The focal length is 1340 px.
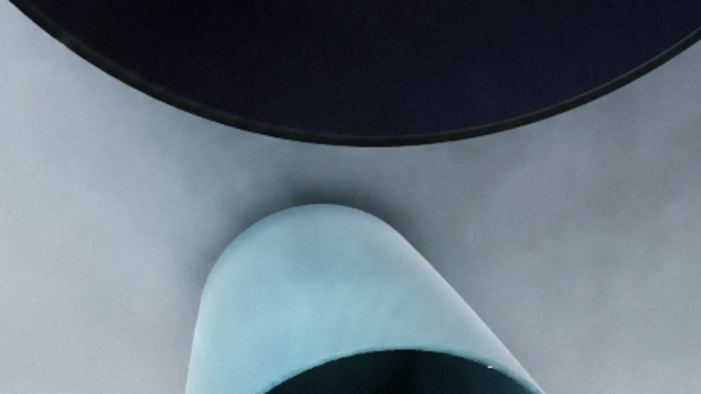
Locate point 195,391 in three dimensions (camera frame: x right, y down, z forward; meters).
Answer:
(-0.029, 0.036, 0.245)

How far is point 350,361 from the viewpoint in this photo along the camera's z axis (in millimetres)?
313

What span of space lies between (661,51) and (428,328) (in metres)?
0.060

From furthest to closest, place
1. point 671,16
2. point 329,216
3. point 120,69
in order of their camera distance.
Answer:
point 329,216, point 671,16, point 120,69

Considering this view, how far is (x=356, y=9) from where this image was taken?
0.832 ft

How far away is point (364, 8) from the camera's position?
0.254 m

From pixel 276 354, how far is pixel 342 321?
13 mm

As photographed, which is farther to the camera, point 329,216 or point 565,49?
point 329,216

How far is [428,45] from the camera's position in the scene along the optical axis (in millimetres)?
247

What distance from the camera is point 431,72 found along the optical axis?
240 millimetres

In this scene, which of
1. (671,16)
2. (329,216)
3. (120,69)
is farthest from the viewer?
(329,216)

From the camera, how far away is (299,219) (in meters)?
0.286

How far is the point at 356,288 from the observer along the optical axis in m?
0.242

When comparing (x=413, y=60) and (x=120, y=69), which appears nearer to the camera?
(x=120, y=69)

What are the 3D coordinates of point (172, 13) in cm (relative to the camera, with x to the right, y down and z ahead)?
(-3.1, -3.3, 23.5)

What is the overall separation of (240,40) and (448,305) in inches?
2.41

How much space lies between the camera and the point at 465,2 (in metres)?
0.254

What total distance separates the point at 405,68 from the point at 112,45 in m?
0.056

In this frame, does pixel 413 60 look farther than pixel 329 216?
No

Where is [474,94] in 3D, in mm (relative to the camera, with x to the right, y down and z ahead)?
(21, -18, 232)

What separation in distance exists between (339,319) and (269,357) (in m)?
0.014

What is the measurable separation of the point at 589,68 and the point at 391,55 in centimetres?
3.6

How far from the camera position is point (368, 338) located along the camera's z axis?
0.723 feet
